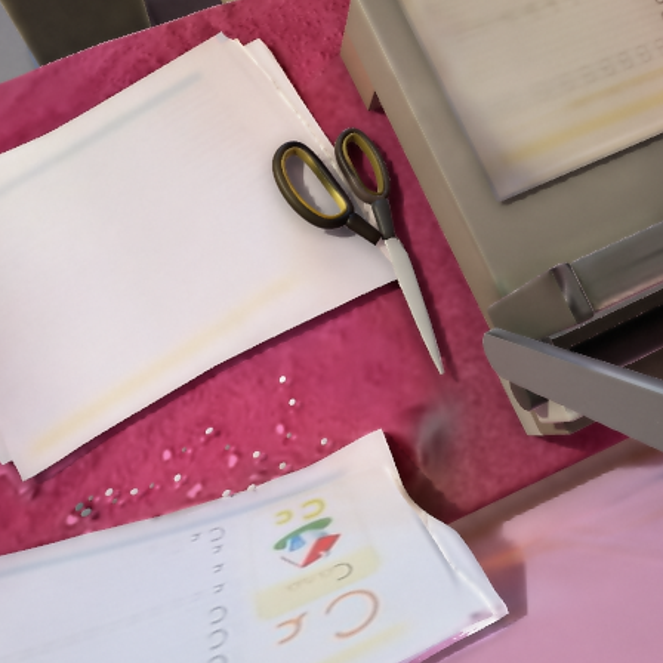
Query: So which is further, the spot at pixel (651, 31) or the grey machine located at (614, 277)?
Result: the spot at pixel (651, 31)
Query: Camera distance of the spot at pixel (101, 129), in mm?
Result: It's 392 mm away.
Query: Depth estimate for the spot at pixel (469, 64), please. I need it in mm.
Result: The camera is 352 mm from the spot at pixel (469, 64).
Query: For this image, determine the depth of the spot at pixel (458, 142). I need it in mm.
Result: Approximately 350 mm.
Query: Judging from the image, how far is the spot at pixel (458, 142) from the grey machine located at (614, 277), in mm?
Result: 120 mm or so.
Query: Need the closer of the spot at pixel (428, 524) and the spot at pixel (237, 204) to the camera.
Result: The spot at pixel (428, 524) is in front.
